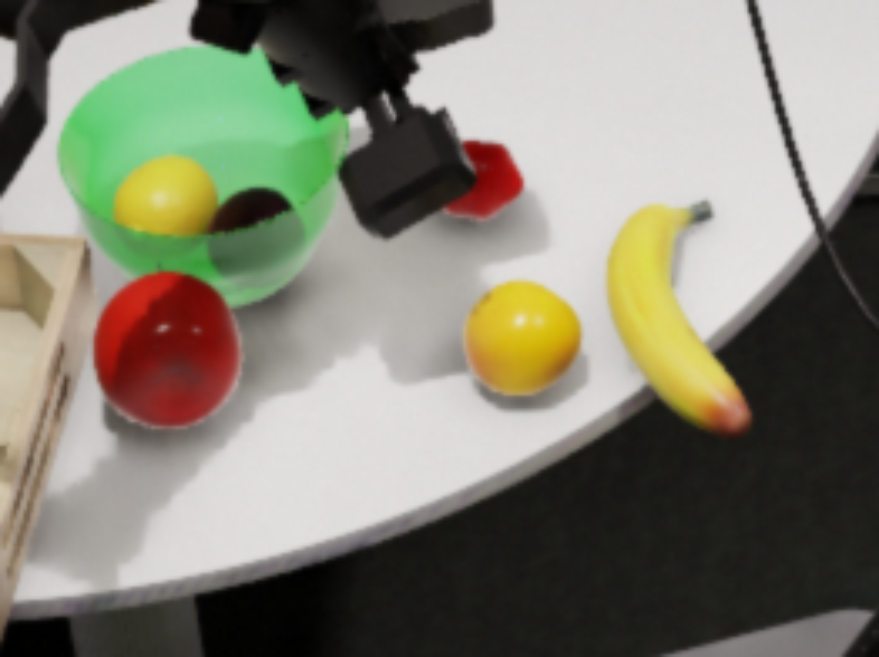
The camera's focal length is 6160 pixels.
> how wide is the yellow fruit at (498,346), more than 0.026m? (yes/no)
Yes.
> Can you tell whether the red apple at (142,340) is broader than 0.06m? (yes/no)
Yes.
